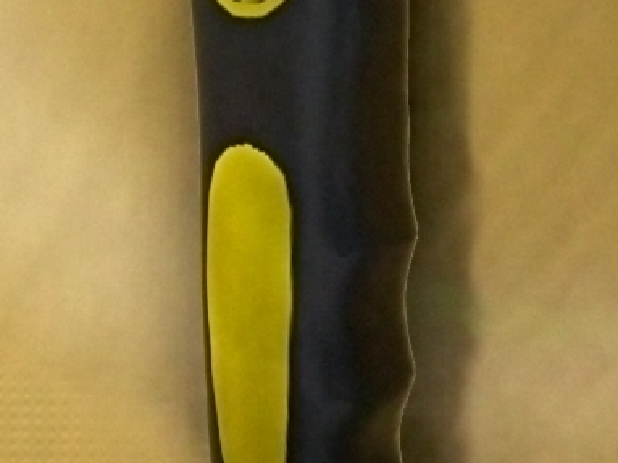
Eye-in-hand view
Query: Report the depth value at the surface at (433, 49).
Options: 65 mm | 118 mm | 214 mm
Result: 118 mm
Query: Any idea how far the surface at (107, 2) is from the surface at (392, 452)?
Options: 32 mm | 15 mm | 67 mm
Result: 67 mm
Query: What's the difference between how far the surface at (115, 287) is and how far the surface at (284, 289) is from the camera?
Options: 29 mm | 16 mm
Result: 29 mm
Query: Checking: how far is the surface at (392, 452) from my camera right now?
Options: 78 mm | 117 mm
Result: 117 mm
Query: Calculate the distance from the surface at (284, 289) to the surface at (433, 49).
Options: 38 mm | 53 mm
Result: 38 mm
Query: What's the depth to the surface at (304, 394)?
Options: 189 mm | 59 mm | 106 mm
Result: 106 mm
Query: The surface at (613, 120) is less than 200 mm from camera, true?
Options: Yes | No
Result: Yes
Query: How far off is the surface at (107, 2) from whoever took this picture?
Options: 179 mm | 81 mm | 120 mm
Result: 120 mm
